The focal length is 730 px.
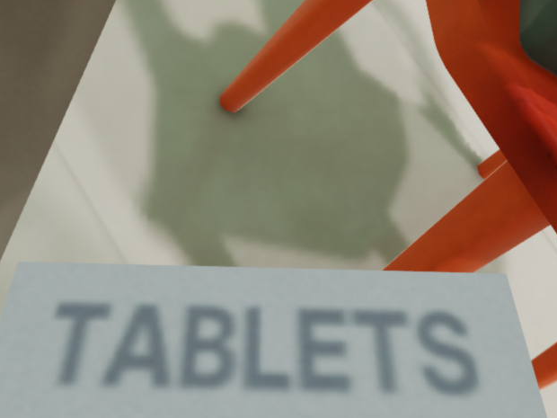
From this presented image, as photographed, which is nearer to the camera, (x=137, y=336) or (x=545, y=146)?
(x=137, y=336)

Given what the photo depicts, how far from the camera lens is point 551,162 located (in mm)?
471

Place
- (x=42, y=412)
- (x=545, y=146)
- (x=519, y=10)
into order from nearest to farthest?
(x=42, y=412) → (x=545, y=146) → (x=519, y=10)

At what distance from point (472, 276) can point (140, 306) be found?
0.04 meters

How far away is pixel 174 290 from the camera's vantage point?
0.09 meters

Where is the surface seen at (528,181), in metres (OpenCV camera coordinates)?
(0.165, -0.018, 0.487)

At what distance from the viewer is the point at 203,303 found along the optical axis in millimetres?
93

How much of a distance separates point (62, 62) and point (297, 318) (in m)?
0.22

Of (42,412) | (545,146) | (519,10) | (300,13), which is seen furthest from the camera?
(300,13)

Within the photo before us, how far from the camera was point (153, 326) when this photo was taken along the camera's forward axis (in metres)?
0.09

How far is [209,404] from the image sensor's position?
0.08m

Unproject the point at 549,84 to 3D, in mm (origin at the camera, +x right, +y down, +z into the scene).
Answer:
(182, -84, 496)

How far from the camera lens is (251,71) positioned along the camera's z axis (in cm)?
79.8

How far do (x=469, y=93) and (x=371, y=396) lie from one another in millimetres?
446

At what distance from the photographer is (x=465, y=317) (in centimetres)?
9.3

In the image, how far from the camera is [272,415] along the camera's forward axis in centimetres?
8.2

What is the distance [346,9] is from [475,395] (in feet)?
2.10

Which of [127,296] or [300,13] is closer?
[127,296]

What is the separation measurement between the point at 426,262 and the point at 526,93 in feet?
0.50

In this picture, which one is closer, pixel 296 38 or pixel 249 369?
pixel 249 369

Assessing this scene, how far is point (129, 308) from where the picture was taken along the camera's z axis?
3.62 inches

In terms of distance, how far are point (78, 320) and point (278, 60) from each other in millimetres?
698

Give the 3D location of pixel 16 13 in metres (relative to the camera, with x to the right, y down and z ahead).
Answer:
(-0.086, -0.064, 0.236)
